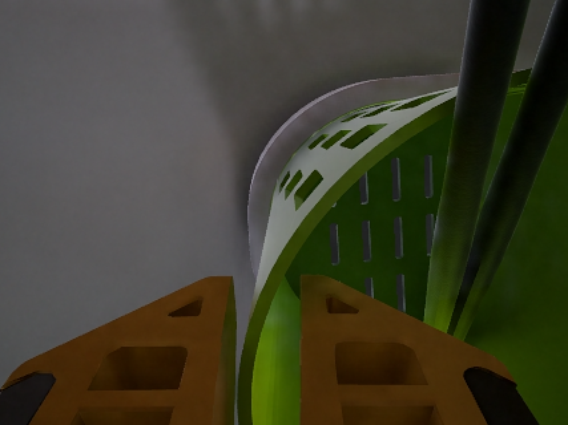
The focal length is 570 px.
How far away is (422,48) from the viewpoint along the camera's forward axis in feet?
0.698

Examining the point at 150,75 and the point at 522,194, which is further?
the point at 150,75

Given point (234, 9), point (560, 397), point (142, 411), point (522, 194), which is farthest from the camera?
point (234, 9)

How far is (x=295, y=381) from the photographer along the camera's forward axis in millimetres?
147

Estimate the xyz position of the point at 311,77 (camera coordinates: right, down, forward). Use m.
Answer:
(0.010, -0.050, 0.212)

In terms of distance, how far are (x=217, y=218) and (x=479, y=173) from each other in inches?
5.83

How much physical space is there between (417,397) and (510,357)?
0.128 m

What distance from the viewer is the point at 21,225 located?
21.6 cm

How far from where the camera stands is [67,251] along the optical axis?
0.721 feet

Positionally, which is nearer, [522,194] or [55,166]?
[522,194]

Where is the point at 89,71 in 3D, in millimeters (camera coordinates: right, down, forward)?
(-70, -51, 205)

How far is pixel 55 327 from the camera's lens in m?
0.226

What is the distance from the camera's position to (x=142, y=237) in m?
0.221

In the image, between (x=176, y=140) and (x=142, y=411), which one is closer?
(x=142, y=411)

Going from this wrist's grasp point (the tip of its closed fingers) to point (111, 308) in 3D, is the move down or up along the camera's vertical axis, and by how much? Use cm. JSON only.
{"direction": "down", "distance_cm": 2.5}

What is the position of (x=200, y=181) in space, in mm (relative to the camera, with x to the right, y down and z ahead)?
(-32, -12, 218)

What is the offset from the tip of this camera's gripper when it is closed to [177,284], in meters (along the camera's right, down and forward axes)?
(-0.040, 0.015, 0.127)

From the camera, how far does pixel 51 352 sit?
2.88 inches

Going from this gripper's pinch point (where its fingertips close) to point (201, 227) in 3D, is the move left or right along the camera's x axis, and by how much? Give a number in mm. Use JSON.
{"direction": "left", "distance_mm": 29}

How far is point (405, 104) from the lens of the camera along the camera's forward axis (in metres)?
0.116

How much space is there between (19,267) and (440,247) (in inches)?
6.71

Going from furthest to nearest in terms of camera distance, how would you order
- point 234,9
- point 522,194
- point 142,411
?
point 234,9
point 522,194
point 142,411

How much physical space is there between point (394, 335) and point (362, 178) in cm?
14.6

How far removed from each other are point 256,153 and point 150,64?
5.0 centimetres

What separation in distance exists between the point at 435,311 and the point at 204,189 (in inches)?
3.95

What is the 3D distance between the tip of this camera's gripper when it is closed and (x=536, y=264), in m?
0.091

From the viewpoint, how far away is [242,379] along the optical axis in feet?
0.260
